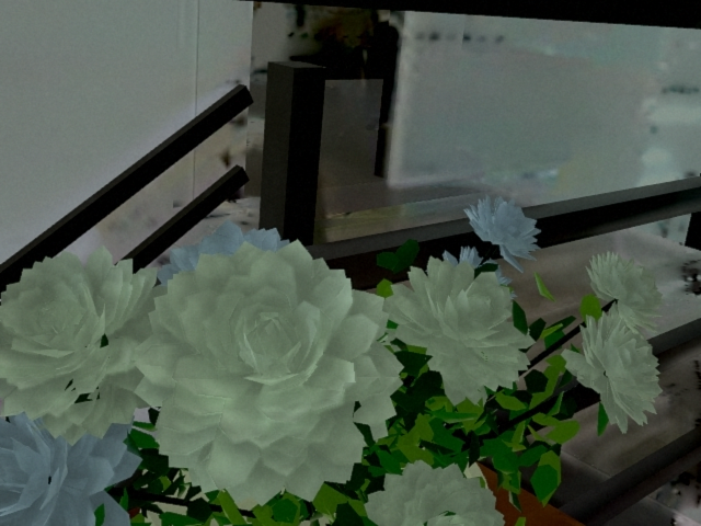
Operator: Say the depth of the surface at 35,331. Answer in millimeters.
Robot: It's about 185 mm away.
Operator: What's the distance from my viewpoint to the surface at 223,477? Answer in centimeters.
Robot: Somewhere near 17 cm.
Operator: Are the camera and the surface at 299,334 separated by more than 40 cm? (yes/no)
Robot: No
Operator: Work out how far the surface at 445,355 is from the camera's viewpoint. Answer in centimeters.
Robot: It's about 22 cm away.
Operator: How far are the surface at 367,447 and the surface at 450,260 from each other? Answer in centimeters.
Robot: Straight line: 7 cm.
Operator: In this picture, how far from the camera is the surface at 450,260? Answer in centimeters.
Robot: It's roughly 27 cm from the lens.
